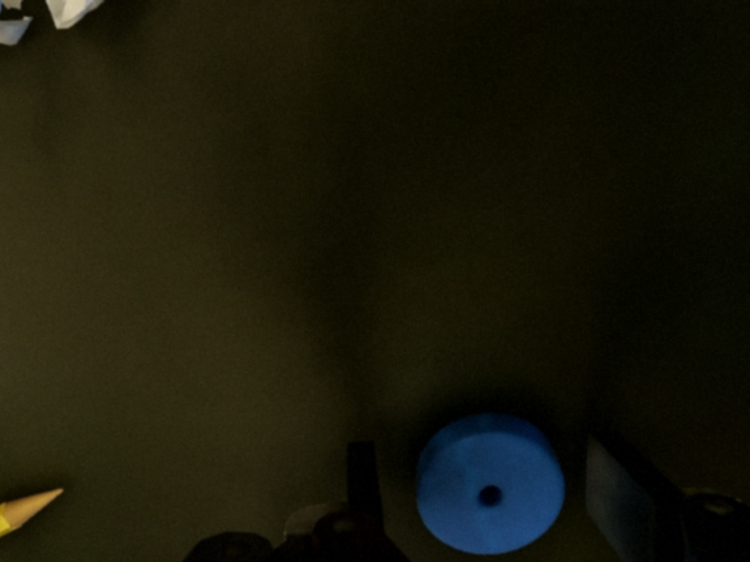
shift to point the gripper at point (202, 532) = Left 7.3 centimetres / down 2.4 centimetres.
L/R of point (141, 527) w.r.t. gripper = Left.
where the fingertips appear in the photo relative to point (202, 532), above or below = Above.
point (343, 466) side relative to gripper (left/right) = Left.
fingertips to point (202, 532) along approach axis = 1.1 centimetres.
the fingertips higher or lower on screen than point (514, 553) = Higher.
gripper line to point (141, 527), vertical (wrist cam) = Down 2.2 centimetres.
